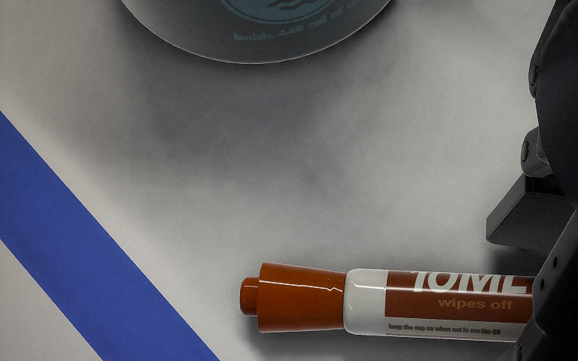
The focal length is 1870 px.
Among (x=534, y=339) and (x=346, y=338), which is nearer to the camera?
(x=534, y=339)

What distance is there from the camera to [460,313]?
1.581ft

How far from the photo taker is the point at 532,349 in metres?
0.429

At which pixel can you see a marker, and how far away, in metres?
[472,307], 0.481 metres

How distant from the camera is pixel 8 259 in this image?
52.2 centimetres

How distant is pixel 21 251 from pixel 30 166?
0.026 meters

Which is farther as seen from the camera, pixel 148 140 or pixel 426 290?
pixel 148 140

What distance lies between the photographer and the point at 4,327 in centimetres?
51.4

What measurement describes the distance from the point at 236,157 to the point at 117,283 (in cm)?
4.9

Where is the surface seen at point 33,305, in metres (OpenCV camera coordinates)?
(-0.070, 0.034, 0.515)

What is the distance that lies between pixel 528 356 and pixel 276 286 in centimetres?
8.3

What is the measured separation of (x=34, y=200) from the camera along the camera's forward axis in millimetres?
528

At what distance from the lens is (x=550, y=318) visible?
1.362ft

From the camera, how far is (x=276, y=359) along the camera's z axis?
0.501 metres

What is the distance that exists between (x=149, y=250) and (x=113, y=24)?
7.3 cm

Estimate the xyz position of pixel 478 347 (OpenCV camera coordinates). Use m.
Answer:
(0.050, 0.044, 0.495)

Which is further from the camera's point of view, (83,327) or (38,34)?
(38,34)

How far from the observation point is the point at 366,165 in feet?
1.707
